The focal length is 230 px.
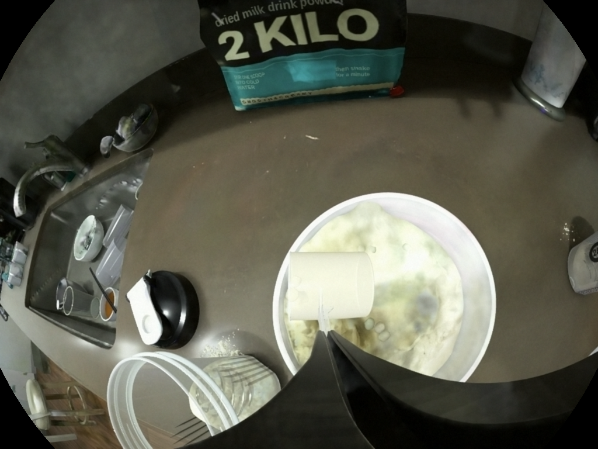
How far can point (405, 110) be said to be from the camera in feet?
0.958

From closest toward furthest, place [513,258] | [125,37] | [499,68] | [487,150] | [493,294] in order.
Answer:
[493,294], [513,258], [487,150], [125,37], [499,68]

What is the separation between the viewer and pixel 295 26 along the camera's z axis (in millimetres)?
214

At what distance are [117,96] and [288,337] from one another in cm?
65.0

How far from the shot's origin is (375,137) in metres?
0.279

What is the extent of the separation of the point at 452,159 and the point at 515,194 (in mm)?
105

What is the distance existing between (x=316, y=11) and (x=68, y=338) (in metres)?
0.691

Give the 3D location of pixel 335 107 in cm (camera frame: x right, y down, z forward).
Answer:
(5.6, -18.0, 31.9)

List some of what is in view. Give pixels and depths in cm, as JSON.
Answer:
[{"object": "clear cup", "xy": [75, 306], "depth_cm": 38.5}, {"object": "white bowl", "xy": [469, 338], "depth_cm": 12.5}, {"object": "black shaker lid", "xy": [155, 313], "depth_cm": 18.6}, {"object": "measuring scoop", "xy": [341, 274], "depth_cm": 12.5}]

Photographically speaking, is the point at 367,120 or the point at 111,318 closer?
the point at 367,120

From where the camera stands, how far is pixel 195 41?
12.85 inches

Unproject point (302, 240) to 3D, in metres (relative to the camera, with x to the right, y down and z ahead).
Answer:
(0.002, 0.012, 0.165)

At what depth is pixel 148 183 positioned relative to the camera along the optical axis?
34.1 centimetres

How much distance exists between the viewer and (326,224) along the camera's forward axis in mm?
174

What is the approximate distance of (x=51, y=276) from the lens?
1.628 ft

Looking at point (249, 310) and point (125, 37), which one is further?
point (125, 37)

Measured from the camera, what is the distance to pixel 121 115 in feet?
1.389

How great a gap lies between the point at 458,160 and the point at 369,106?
0.155 meters
